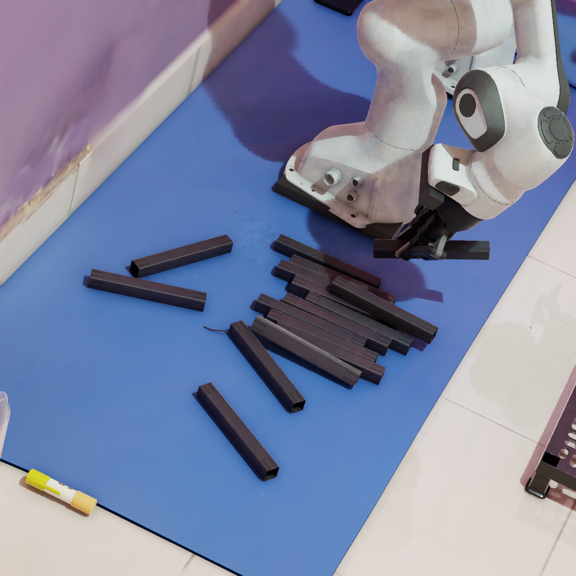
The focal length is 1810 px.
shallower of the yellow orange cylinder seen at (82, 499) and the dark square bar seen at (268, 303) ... The yellow orange cylinder
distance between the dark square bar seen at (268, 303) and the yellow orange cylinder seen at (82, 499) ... 0.49 metres
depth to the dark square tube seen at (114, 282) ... 2.58 metres
